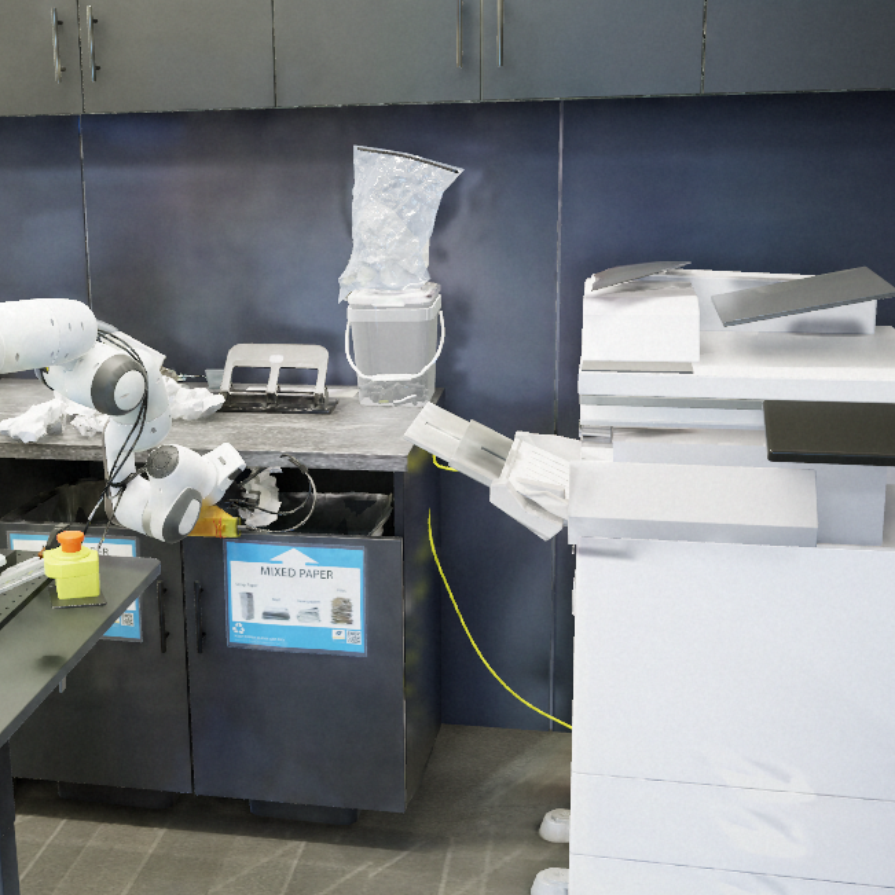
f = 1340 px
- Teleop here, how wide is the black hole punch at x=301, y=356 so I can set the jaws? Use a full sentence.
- Side to side, the width of the black hole punch at x=301, y=356 is about 0.8 feet.
